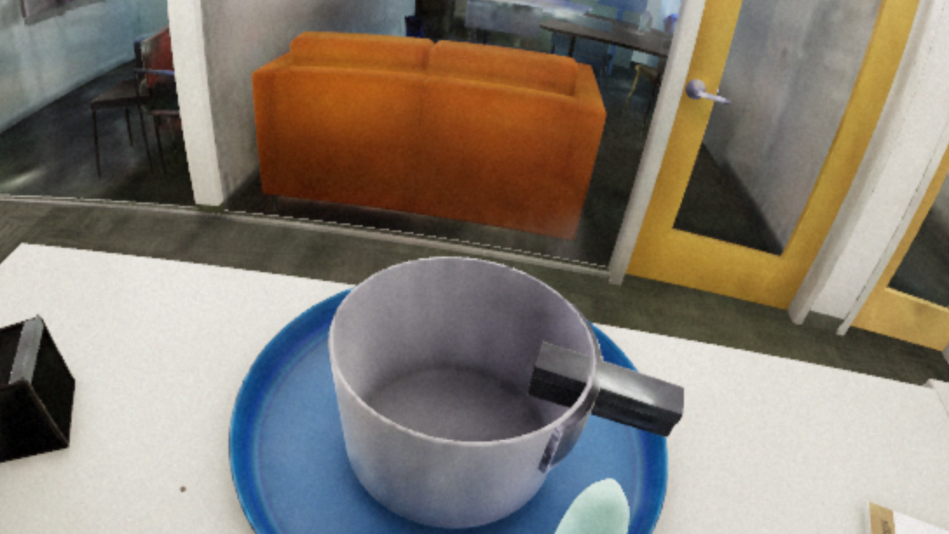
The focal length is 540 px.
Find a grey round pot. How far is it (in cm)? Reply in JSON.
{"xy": [459, 384], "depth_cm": 32.3}
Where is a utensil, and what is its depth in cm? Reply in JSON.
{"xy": [597, 527], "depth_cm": 14.3}
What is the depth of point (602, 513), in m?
0.141
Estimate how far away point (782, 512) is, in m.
0.274
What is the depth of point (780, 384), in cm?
35.5
